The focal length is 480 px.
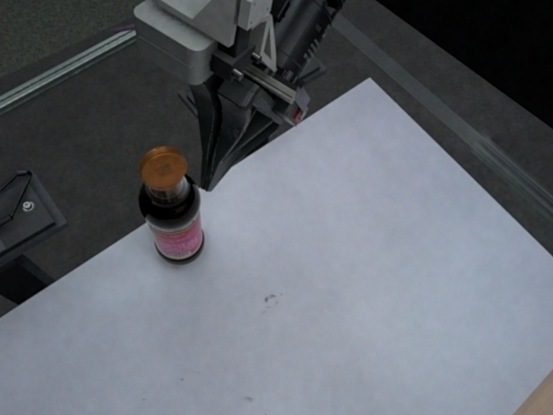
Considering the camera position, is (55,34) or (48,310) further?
(55,34)

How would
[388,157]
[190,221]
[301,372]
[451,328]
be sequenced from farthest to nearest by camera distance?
[388,157], [451,328], [301,372], [190,221]

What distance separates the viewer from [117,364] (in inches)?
22.98

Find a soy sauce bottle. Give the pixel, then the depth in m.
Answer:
(166, 169), 0.418 m

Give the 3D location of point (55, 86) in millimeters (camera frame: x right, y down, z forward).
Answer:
(-697, -381, 1518)

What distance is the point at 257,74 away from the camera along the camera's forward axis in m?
0.284

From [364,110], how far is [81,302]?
0.506 m

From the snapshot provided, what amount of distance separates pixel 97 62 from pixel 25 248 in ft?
3.645

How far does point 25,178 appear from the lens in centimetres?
65.6

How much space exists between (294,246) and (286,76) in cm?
40.7

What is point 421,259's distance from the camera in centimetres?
67.9

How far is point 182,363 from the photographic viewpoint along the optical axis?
59.1 centimetres

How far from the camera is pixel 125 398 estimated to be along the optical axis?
0.569 metres

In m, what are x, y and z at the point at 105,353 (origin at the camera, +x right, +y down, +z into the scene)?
(-0.209, 0.179, 0.587)

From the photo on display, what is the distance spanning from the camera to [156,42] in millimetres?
233

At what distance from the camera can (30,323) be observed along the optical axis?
1.945 feet

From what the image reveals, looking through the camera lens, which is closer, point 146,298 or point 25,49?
point 146,298

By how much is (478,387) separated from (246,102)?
52.5 cm
